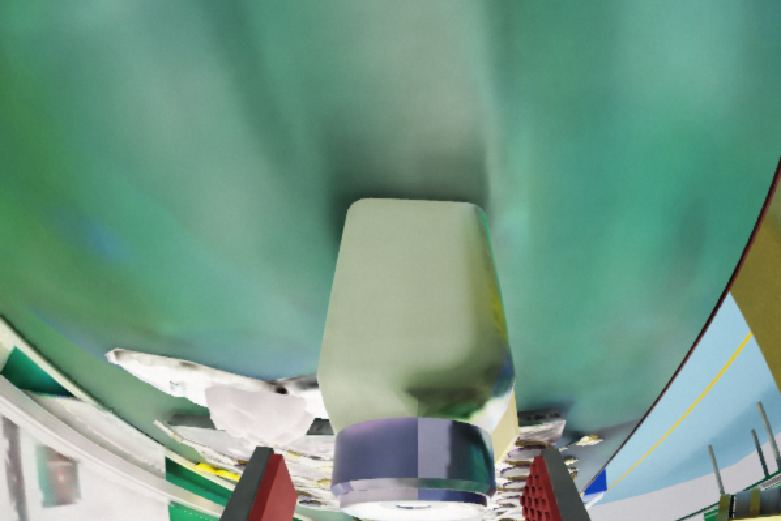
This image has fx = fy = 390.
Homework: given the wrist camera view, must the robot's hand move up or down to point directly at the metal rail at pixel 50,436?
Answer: down
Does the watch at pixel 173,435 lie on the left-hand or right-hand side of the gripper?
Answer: left
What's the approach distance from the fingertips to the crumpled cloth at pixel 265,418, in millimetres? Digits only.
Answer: 115
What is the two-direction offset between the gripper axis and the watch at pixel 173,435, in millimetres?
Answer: 248 left and 195 down
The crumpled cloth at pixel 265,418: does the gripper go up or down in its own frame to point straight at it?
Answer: down
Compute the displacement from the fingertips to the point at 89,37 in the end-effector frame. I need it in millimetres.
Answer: 117 left, 133 up and 46 forward
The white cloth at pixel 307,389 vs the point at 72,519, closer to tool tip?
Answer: white cloth at pixel 307,389
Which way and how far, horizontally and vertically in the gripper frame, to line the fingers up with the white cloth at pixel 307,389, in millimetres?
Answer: 71 left and 82 down
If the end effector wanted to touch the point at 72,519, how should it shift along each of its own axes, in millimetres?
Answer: 359 left, 245 down and 44 forward
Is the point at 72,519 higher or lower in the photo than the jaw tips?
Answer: lower
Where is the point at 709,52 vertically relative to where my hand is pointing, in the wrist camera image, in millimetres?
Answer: 123 up
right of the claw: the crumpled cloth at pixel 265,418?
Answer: no
